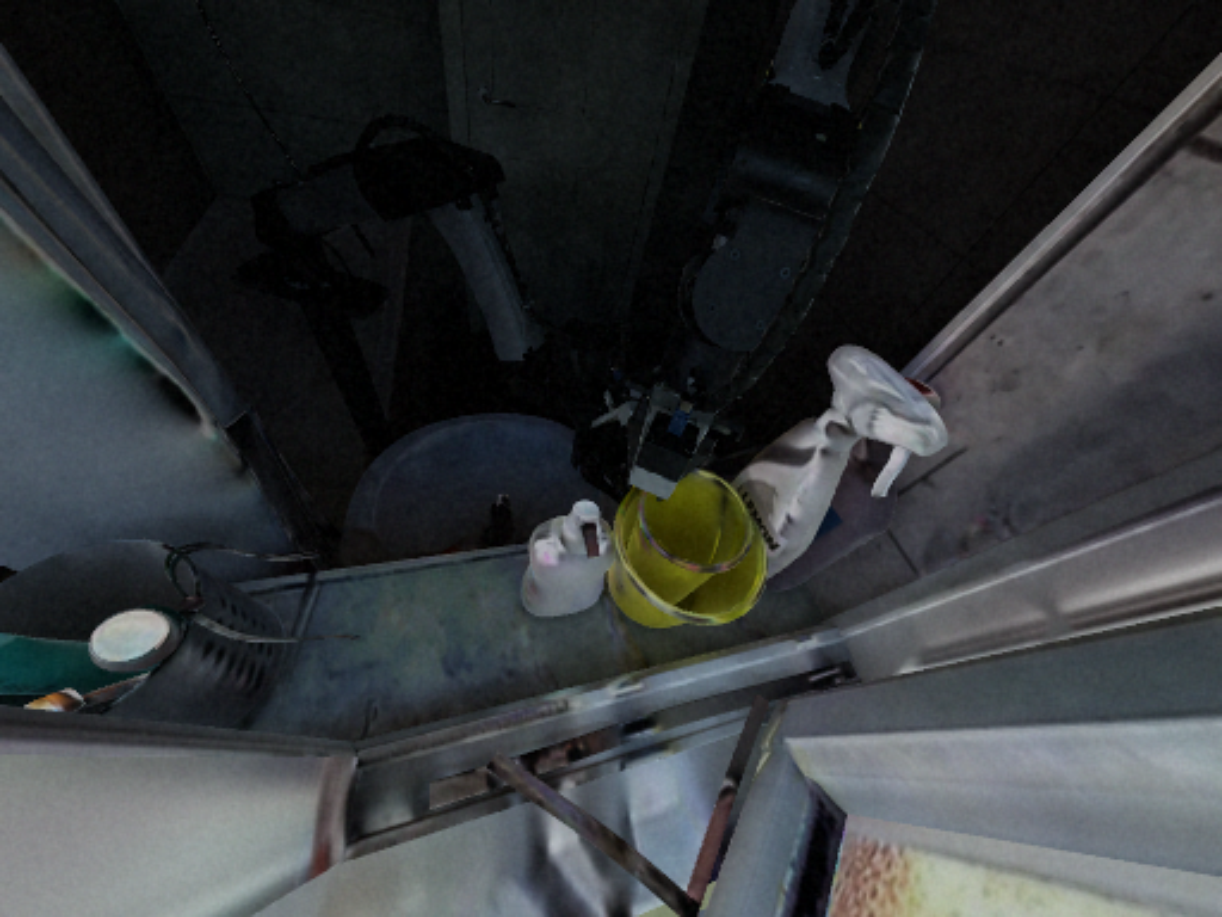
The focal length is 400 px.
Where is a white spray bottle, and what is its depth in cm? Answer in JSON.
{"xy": [803, 462], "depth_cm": 34.6}
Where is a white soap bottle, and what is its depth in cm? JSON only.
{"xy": [574, 591], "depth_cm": 36.8}
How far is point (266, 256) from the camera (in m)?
0.66
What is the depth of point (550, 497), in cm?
84.8
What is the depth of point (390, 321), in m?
1.29
